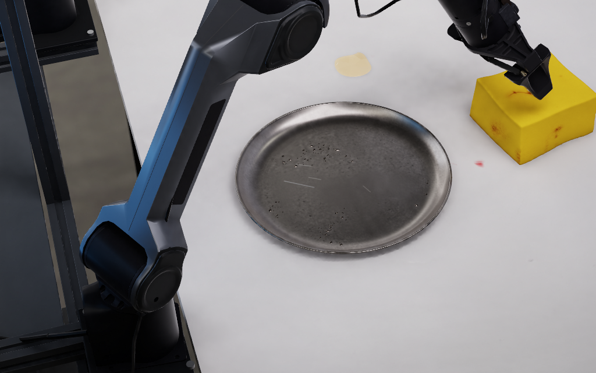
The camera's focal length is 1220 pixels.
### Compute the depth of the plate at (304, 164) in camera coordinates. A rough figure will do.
1.5 meters

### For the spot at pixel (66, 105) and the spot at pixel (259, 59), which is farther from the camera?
the spot at pixel (66, 105)

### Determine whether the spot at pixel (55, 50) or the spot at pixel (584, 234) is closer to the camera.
the spot at pixel (584, 234)

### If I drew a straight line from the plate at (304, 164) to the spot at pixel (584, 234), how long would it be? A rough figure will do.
0.4 meters

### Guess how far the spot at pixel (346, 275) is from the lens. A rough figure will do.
1.4 meters

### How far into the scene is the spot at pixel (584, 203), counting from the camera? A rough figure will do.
1.5 meters

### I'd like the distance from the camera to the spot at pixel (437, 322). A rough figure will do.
1.3 meters

